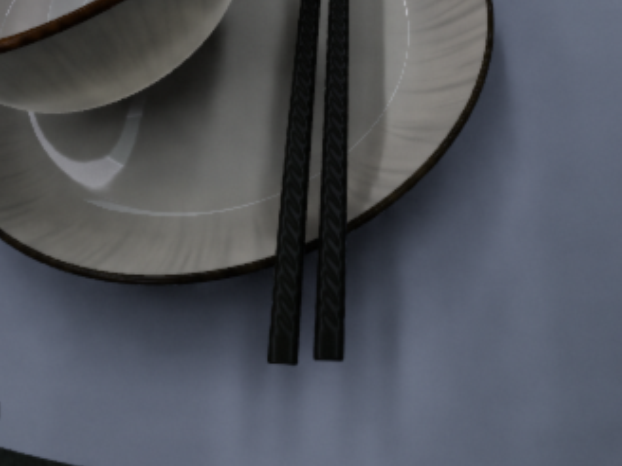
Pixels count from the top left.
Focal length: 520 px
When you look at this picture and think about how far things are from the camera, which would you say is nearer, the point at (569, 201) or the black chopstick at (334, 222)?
the black chopstick at (334, 222)
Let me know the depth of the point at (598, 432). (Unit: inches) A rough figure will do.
about 5 in
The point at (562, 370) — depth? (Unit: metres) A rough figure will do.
about 0.13 m
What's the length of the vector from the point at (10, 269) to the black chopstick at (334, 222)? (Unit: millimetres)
about 107 mm
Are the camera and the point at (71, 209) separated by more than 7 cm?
yes
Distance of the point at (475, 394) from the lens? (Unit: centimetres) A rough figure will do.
about 13 cm
